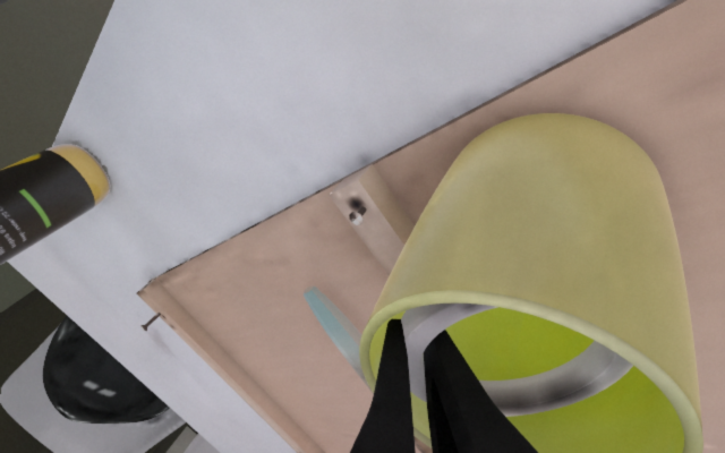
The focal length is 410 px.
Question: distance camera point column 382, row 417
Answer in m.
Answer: 0.078 m or so.

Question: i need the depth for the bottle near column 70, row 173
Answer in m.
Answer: Estimated at 0.282 m.

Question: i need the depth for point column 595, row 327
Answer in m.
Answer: 0.074 m or so.

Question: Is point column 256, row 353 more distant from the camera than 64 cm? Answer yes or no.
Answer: no

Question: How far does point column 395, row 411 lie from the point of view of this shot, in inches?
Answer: It's 3.1 in away.

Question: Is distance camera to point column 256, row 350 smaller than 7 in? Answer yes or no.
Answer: no

